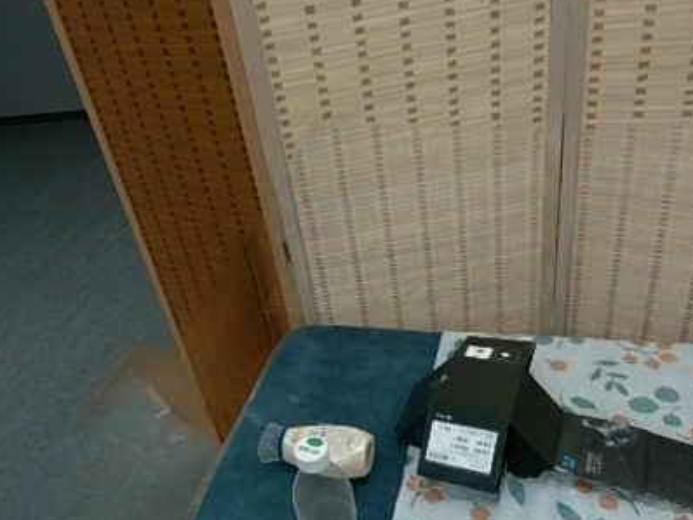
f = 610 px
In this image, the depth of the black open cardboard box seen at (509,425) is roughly twenty-eight inches.
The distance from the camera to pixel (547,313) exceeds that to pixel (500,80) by nine inches.
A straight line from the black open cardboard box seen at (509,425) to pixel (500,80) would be twenty-two inches long.
